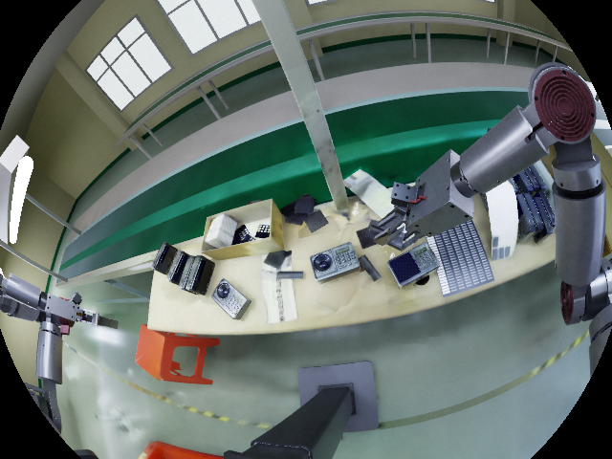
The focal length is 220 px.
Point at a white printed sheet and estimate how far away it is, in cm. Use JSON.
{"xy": [281, 291], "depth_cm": 54.5}
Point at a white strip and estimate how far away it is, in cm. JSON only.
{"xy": [500, 229], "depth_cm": 39.2}
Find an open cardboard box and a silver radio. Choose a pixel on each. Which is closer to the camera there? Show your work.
Open cardboard box: pixel (255, 247), depth ≈ 57.2 cm
Silver radio: pixel (337, 260), depth ≈ 50.8 cm
Compare the depths: 50.8 < 57.2
Closer to the camera: silver radio
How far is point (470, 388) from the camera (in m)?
0.744
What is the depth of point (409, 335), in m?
1.024
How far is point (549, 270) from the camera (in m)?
0.813
